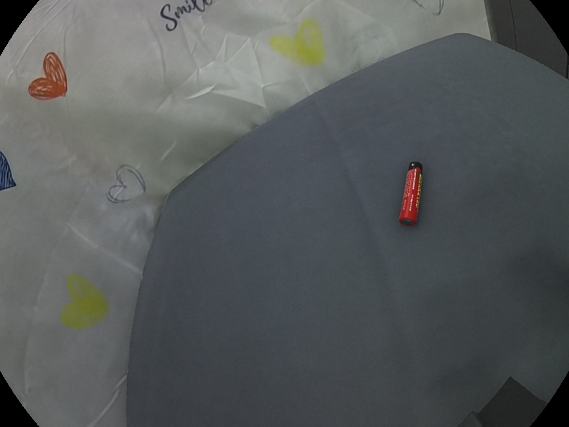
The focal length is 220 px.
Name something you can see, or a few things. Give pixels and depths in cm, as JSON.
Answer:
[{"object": "red battery", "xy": [412, 181], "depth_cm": 11.9}]

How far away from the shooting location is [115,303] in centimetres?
23.0

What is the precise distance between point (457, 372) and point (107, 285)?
369mm

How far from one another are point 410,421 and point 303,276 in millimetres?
108

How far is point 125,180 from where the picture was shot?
31.6cm

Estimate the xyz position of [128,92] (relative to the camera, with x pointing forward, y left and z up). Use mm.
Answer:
(211, 203, 157)

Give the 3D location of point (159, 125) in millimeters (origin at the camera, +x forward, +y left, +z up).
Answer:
(261, 174, 122)

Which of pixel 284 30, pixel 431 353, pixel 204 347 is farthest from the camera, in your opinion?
pixel 284 30

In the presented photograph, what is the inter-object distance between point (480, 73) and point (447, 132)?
0.377 ft

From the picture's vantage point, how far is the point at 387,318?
0.10m

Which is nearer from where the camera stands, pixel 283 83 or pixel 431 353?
pixel 431 353

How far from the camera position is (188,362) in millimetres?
146

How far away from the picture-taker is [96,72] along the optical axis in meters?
0.18

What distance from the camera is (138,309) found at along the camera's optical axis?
0.23 metres

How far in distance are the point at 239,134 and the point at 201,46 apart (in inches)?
5.81

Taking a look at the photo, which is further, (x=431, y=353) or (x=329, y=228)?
(x=329, y=228)

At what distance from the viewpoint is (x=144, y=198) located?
346 mm

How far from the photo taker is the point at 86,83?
174 millimetres
